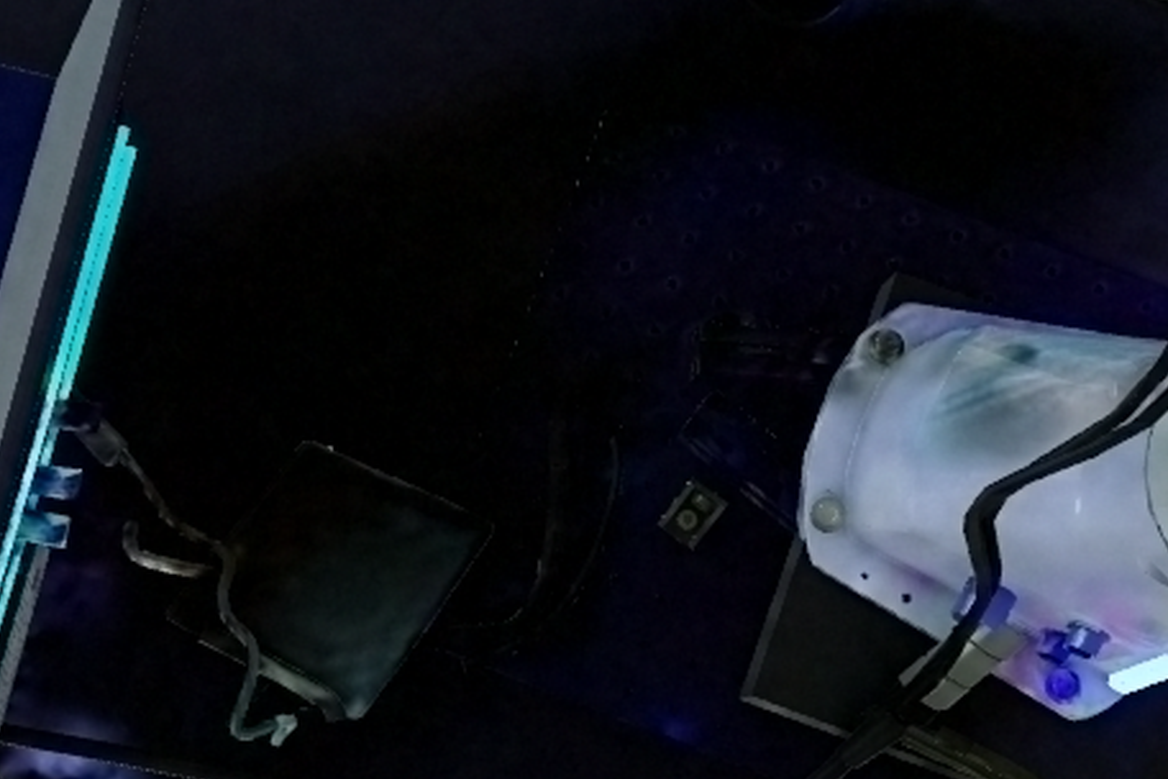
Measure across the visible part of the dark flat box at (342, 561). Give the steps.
Physical size ≈ 10.2 cm
Endpoints: (259, 499), (427, 625)
Size in pixels = sqrt((427 - 259)^2 + (625 - 499)^2) = 210 px
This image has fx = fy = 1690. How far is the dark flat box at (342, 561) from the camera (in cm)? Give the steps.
Distance = focal length * physical size / size in pixels = 1690 * 10.2 / 210 = 82.1 cm
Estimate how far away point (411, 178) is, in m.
0.878
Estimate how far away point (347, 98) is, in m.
0.883
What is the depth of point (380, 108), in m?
0.883
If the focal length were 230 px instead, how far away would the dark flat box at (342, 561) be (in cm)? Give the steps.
Distance = focal length * physical size / size in pixels = 230 * 10.2 / 210 = 11.2 cm
